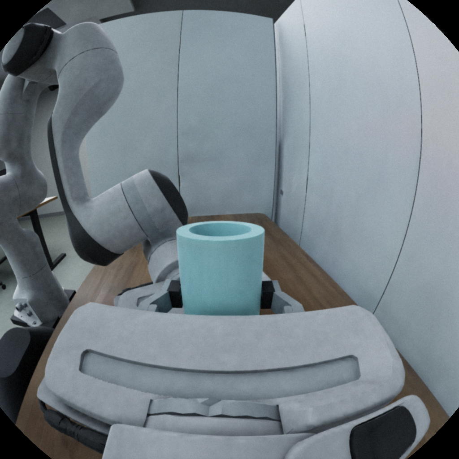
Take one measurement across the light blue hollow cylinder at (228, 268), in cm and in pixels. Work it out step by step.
Physical size ≈ 5.7 cm
Opposite edges: (178, 268), (262, 268)
Size in pixels = 262 - 178 = 84 px
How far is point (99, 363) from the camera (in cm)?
7.1
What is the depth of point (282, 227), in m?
0.867
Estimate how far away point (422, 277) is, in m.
0.241
